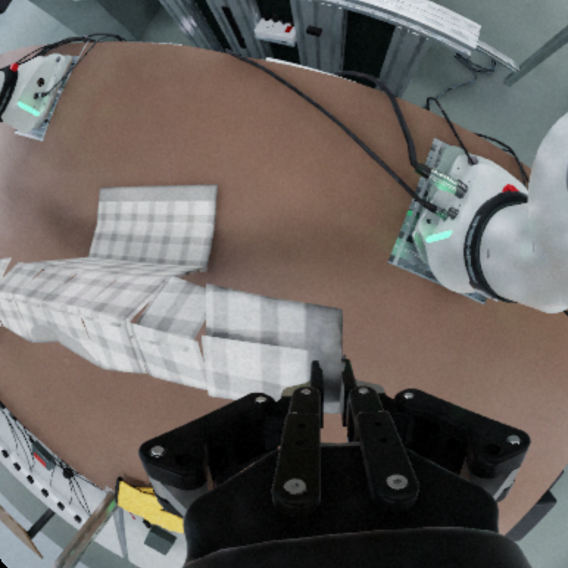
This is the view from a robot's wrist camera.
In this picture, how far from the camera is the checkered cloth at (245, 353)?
approximately 19.1cm
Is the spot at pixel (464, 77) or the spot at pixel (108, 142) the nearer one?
the spot at pixel (108, 142)
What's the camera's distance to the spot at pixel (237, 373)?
approximately 19.6cm
